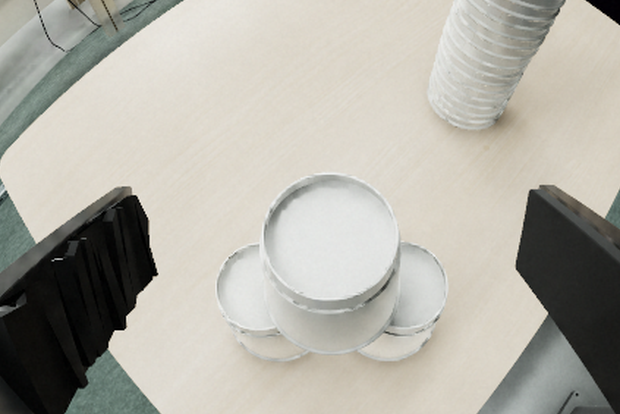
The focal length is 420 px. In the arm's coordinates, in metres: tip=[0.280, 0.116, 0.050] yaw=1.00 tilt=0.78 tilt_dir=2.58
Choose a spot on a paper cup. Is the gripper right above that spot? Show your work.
Paper cup: pixel (317, 275)
Going straight down, the gripper lands at: (335, 313)
Error right in the picture ~ -0.008 m
Error up in the picture ~ 0.015 m
Picture right, in the arm's axes = (cos(yaw), sin(yaw)) = (cos(1.00), sin(1.00)) = (0.540, 0.841)
Picture up, in the arm's axes = (-sin(yaw), cos(yaw)) = (-0.841, 0.540)
Move = error right * picture right + error up * picture up = -0.008 * (0.540, 0.841) + 0.015 * (-0.841, 0.540) = (-0.017, 0.001) m
New position = tip + move = (0.280, 0.116) + (-0.017, 0.001) = (0.263, 0.117) m
Distance to move = sqrt((-0.017)**2 + 0.001**2) = 0.017 m
Lined up (within 0.02 m)? 0.017 < 0.02, so yes
